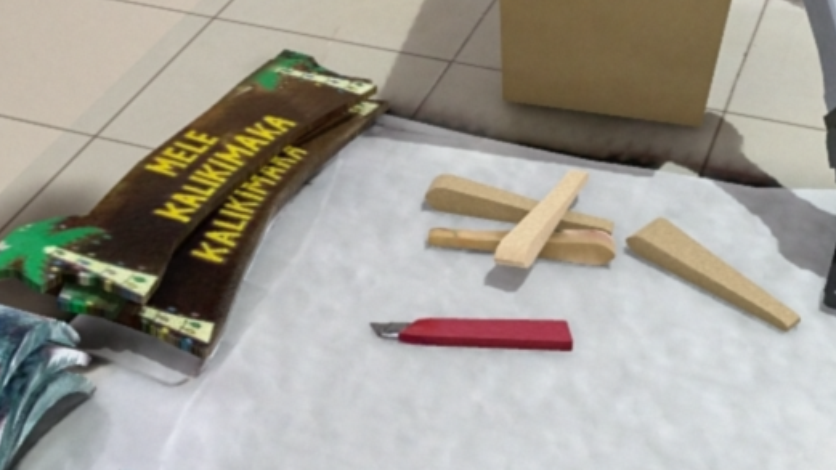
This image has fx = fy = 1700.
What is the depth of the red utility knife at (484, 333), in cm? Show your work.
True size ≈ 16.9 cm
Endpoints: (374, 332), (571, 335)
Size in the image = √((571 − 374)² + (335 − 332)²) = 197 px
Depth = focal length × true size ÷ size in the image = 1700 × 16.9 ÷ 197 = 145.8 cm
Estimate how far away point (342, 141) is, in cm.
175.5
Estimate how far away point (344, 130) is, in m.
1.77
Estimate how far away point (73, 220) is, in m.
1.55
